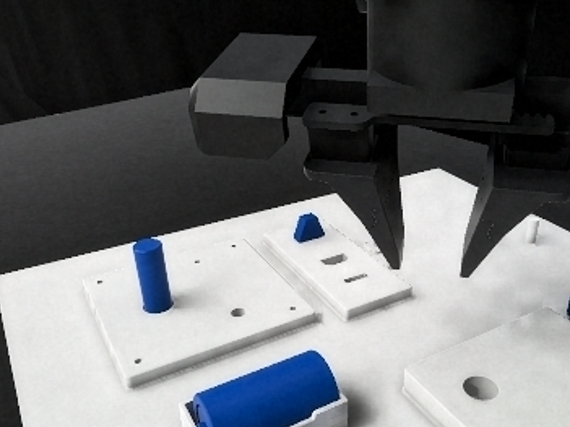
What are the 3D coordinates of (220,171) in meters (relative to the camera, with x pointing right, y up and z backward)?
(-0.062, 0.041, -0.591)

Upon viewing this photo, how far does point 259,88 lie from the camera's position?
216 mm

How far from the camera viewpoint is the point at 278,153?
0.633 meters

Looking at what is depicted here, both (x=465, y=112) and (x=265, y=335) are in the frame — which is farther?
(x=265, y=335)

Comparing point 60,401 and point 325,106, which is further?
point 60,401

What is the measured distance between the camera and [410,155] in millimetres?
615

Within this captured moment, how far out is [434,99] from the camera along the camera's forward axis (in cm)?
19.2

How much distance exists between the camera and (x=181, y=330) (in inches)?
13.10

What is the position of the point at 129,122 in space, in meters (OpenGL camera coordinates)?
(-0.187, 0.110, -0.749)

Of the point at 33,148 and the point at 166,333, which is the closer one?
the point at 166,333

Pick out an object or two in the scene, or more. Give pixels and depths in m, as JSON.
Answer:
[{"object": "large blue cylinder", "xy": [276, 385], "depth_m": 0.253}]

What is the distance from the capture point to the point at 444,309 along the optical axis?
1.147ft

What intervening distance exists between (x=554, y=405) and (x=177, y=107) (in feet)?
2.134

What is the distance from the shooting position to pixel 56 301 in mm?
382

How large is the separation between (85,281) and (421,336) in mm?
214

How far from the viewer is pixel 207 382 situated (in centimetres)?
30.4

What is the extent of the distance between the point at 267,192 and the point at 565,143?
35.5cm

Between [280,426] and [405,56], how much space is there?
0.525ft
